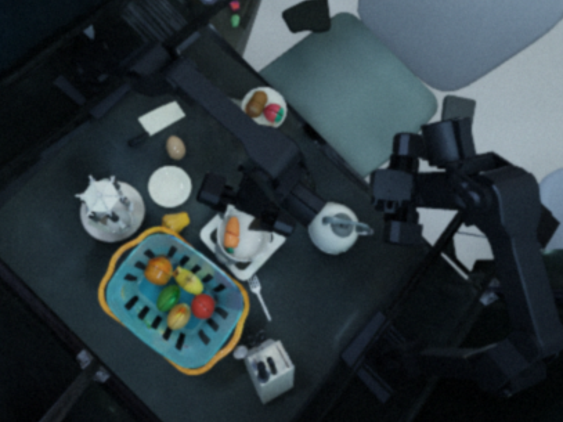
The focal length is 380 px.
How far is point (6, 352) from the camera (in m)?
0.58
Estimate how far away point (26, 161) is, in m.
0.85
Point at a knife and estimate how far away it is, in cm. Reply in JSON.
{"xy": [152, 122], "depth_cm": 92.6}
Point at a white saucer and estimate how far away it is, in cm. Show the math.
Pixel: (162, 188)
Edge pixels: (148, 186), (190, 186)
Size in pixels = 190 - 148 = 42 px
Actual size ~ 9.7 cm
Distance = focal length * actual size / size in pixels = 380 * 9.7 / 42 = 87.8 cm
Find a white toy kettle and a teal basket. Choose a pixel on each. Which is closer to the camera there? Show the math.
White toy kettle: pixel (322, 219), depth ~ 86.4 cm
Teal basket: pixel (181, 359), depth ~ 71.7 cm
Compare the depths: 71.7 < 86.4
Answer: teal basket
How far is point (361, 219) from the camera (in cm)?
97.0
